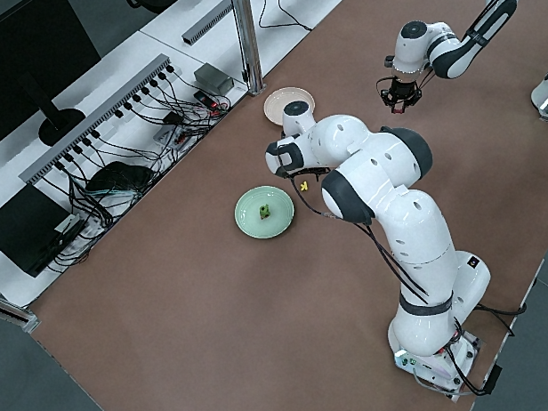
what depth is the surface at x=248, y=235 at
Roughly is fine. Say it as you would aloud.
One hundred forty-two centimetres.
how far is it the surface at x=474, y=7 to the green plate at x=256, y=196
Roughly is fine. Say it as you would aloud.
One hundred thirty-four centimetres.
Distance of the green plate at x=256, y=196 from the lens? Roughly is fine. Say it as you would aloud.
One hundred forty-eight centimetres.
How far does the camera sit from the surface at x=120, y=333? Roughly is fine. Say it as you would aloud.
One hundred thirty centimetres.
